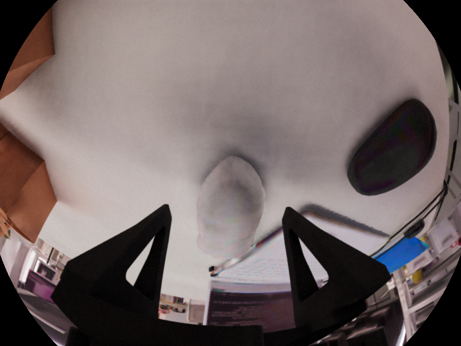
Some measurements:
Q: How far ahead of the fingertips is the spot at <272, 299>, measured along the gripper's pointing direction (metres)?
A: 0.021 metres
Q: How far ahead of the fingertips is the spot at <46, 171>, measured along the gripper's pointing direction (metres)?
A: 0.024 metres
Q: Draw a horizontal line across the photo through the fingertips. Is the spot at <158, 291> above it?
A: nope
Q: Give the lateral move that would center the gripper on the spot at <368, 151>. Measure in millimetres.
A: 102 millimetres right
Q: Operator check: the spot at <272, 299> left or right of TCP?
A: right
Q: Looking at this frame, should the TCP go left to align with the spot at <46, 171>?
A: yep
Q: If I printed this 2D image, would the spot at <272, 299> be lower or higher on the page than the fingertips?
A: lower
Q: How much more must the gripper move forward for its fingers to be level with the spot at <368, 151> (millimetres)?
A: 6 millimetres
